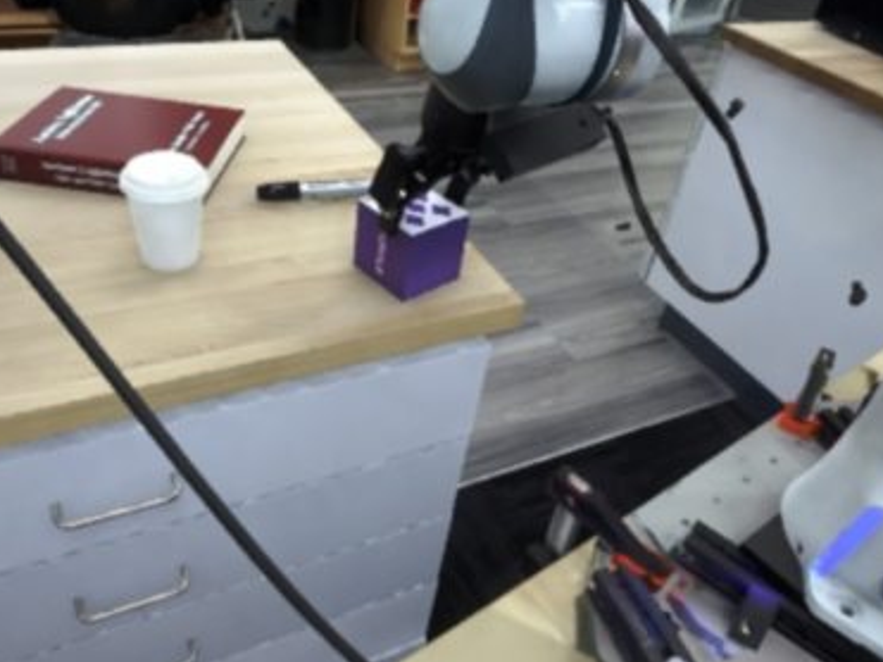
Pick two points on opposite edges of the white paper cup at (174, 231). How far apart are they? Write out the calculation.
Actual span ≈ 5.7 cm
Opposite edges: (138, 234), (199, 230)
Span in the image = √((199 - 138)² + (234 - 230)²) = 61 px
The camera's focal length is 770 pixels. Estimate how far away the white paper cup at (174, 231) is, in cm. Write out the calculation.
Depth = focal length × actual span / span in the image = 770 × 5.7 / 61 = 72.0 cm
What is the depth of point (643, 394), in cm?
203.9
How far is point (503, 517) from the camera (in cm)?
165.4
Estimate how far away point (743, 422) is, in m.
1.996
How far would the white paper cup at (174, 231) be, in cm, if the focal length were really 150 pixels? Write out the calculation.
Depth = focal length × actual span / span in the image = 150 × 5.7 / 61 = 14.0 cm
